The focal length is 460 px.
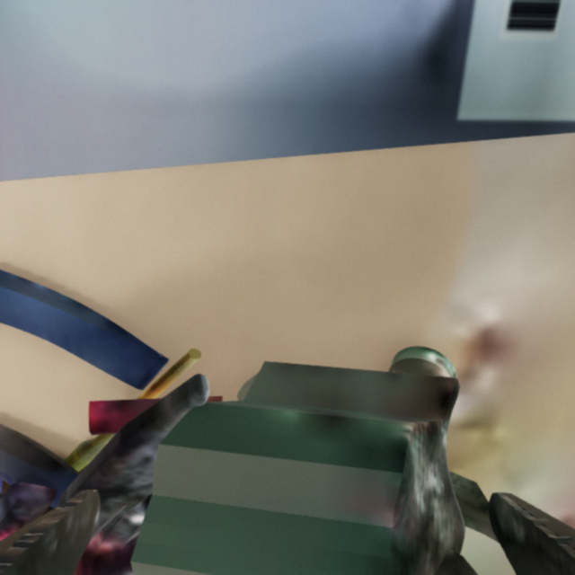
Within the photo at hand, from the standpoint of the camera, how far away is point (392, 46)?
0.109 metres

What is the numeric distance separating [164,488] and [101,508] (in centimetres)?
4.8

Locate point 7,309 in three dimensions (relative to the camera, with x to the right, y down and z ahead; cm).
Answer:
(-7.3, 0.6, 12.0)

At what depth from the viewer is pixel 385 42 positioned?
4.28 inches

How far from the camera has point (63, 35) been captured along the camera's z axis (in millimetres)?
104

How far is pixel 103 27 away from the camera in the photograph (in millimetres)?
104

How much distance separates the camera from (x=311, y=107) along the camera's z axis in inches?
4.47

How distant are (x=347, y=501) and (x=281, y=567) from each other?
0.63 inches

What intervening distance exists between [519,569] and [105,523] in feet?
0.344

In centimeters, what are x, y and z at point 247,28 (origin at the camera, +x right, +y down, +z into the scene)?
(-0.9, -6.0, 10.6)

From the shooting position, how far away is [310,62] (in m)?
0.109

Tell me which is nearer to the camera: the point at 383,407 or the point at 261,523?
the point at 261,523

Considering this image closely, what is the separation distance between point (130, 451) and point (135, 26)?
9.8 cm

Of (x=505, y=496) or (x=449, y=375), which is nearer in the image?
(x=505, y=496)

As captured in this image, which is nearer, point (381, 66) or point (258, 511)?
point (258, 511)

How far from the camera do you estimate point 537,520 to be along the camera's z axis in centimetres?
7.4

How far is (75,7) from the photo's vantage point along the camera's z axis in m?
0.102

